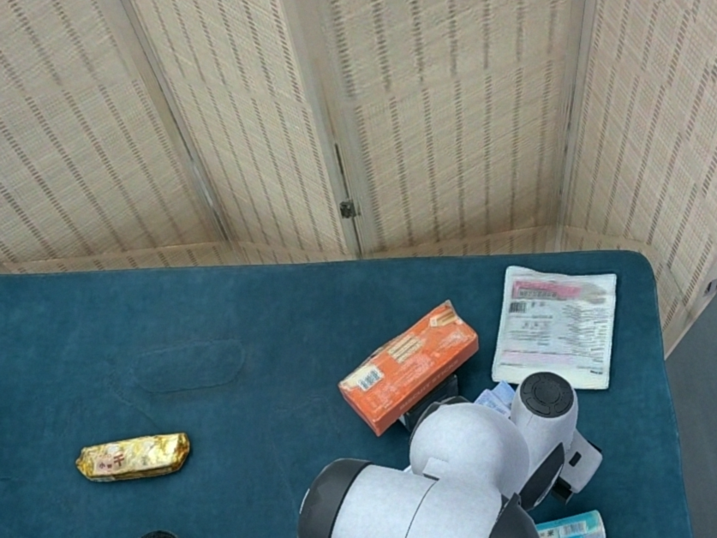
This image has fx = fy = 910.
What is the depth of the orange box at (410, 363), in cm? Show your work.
Physical size ≈ 22.4 cm
Endpoints: (356, 411), (461, 320)
Size in the image = √((461 − 356)² + (411 − 320)²) = 139 px
Depth = focal length × physical size / size in the image = 910 × 22.4 / 139 = 146.6 cm
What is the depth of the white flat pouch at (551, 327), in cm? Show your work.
Physical size ≈ 19.6 cm
Endpoints: (500, 323), (612, 332)
Size in the image = √((612 − 500)² + (332 − 323)²) = 112 px
Depth = focal length × physical size / size in the image = 910 × 19.6 / 112 = 159.2 cm
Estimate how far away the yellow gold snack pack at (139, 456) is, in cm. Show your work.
Physical size ≈ 18.6 cm
Endpoints: (76, 464), (188, 451)
Size in the image = √((188 − 76)² + (464 − 451)²) = 113 px
Depth = focal length × physical size / size in the image = 910 × 18.6 / 113 = 149.8 cm
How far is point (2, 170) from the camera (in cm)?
168.4
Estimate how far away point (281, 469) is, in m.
1.50
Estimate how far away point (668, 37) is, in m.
1.40
